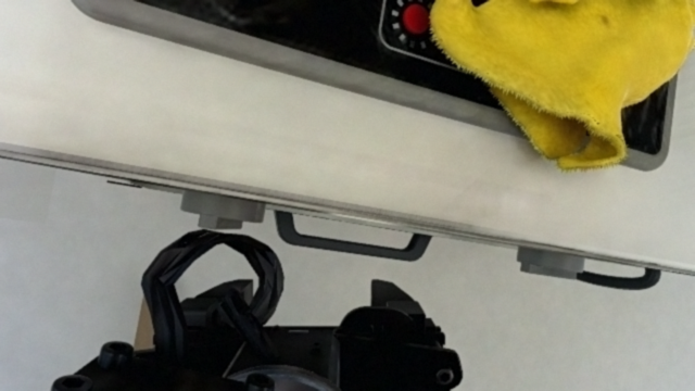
- Robot, how far up or down in your own frame do you need to shift to line up with pixel (x=636, y=123)?
- 85 millimetres up.
- Tell me how to nudge the arm so it's aiming right at pixel (x=658, y=142).
- 179 millimetres to the right, then 75 millimetres up.
- which way in the cam pic up or down so the jaws face pixel (x=552, y=260)
- Up.
- Am I to the right of pixel (x=552, y=260), meaning I should slide left?
- No.
- Where does pixel (x=636, y=123) sit laterally compared with the fingertips?
- 164 millimetres to the right.
